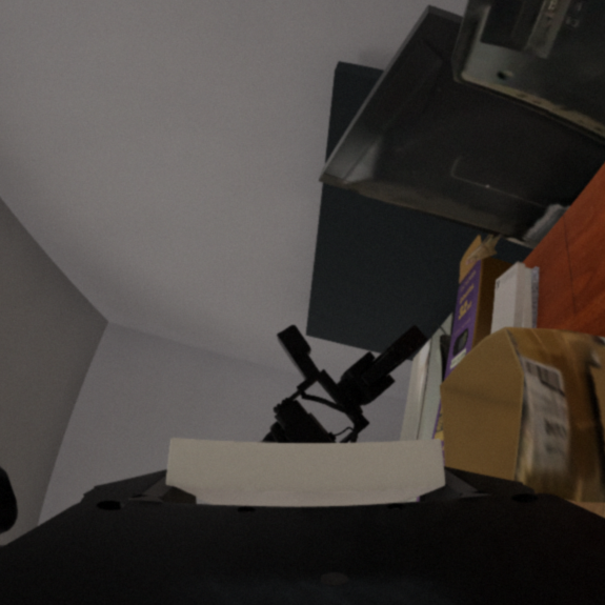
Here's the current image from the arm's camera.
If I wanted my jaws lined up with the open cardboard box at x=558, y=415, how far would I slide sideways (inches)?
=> 8.2 inches to the right.
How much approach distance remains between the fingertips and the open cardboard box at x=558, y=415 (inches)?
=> 5.0 inches.
